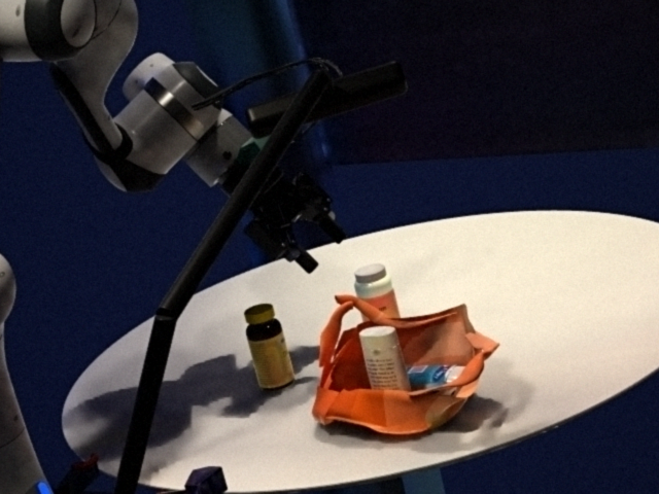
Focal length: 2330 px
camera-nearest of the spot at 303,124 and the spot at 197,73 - the spot at 303,124
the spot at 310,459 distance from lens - 2.81 m
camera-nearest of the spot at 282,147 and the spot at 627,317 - the spot at 282,147
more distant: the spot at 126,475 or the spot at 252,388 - the spot at 252,388
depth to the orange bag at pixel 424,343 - 2.95 m
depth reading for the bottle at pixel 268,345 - 3.02 m
